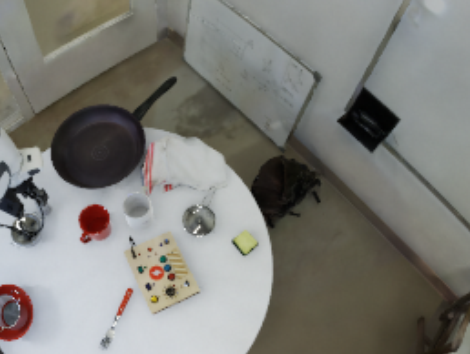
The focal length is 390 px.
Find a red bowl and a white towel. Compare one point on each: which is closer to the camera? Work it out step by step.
Red bowl: at (6, 334), depth: about 88.7 cm
White towel: at (183, 168), depth: about 120.9 cm
Depths: 88.7 < 120.9
Closer: red bowl
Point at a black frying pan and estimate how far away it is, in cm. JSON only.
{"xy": [104, 157], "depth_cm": 120.6}
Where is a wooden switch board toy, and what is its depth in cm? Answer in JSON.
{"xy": [175, 280], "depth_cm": 104.1}
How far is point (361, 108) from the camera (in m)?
1.592
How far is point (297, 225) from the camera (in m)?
1.998
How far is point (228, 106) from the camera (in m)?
2.285
